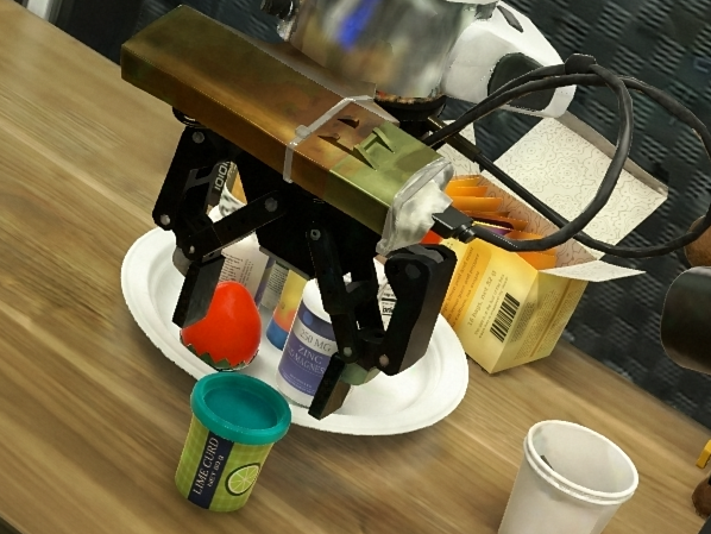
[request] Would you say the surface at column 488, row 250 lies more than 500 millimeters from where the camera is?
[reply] yes
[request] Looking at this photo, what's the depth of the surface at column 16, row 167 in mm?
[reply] About 1005 millimeters.
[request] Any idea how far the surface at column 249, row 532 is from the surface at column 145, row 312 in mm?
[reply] 158 millimeters or so.
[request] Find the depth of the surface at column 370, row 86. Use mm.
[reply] Depth: 634 millimeters.
